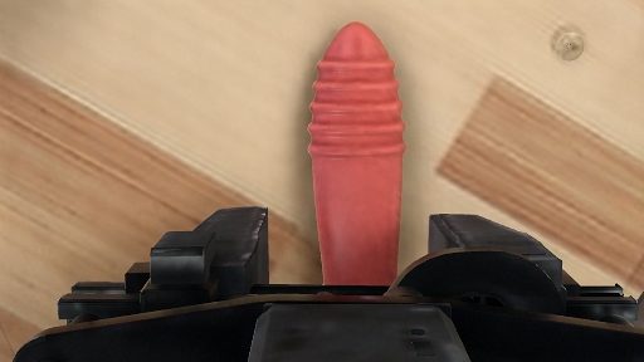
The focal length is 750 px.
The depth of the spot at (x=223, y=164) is 19.7 centimetres.
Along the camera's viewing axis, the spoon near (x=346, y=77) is 18.0 centimetres out.
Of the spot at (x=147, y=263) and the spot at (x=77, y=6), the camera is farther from the spot at (x=77, y=6).
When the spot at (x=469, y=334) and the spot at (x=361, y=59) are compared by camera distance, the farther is the spot at (x=361, y=59).
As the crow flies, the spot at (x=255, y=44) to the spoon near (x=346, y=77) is 2.7 centimetres.
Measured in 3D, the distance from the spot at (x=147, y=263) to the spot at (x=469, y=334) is 6.1 centimetres.
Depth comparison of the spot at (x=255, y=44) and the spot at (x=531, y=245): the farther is the spot at (x=255, y=44).
